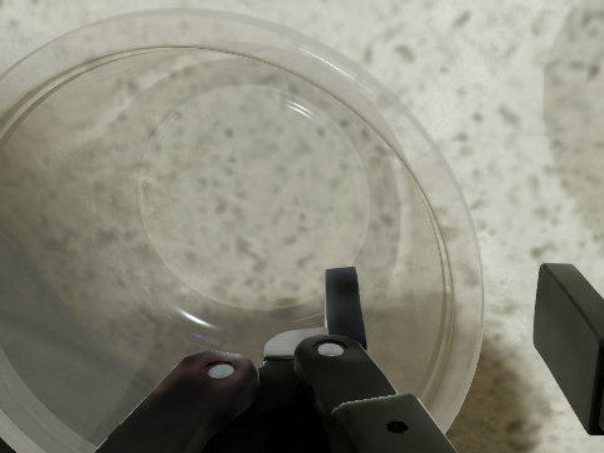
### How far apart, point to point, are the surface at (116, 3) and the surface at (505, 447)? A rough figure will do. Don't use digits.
Twenty-one centimetres.

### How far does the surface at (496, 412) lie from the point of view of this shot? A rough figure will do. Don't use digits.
Twenty-six centimetres.

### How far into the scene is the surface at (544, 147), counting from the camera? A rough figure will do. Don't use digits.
Twenty-two centimetres.

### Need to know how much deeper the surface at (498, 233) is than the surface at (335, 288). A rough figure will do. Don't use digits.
Eight centimetres.

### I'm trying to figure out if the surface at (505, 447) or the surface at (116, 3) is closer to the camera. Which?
The surface at (116, 3).

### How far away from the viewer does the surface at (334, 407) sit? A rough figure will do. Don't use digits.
Eleven centimetres.

